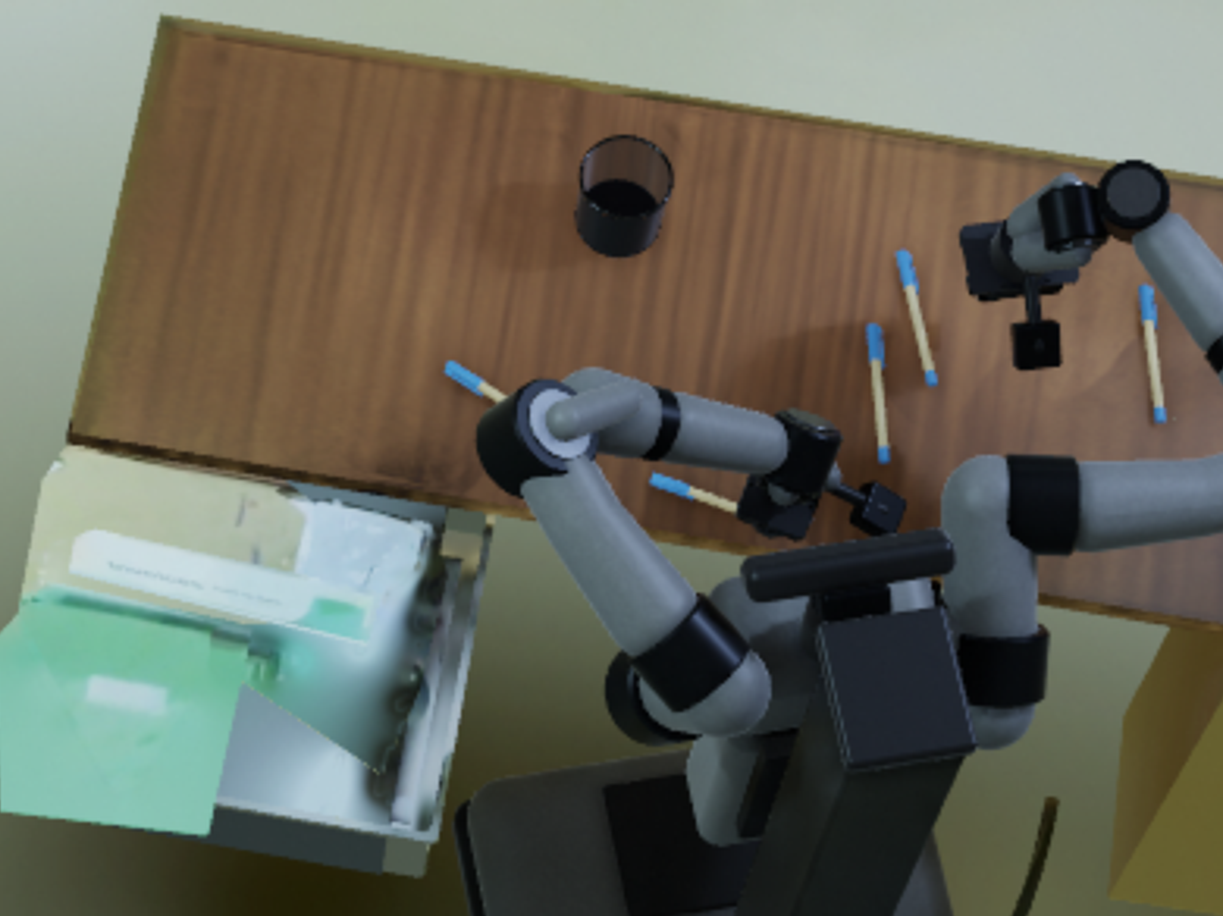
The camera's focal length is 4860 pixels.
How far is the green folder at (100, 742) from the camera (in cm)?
464.6
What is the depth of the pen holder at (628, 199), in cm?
462.1
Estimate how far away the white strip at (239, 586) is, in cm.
449.9
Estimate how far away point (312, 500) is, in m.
4.561
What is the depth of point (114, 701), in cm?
447.0
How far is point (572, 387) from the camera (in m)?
4.130
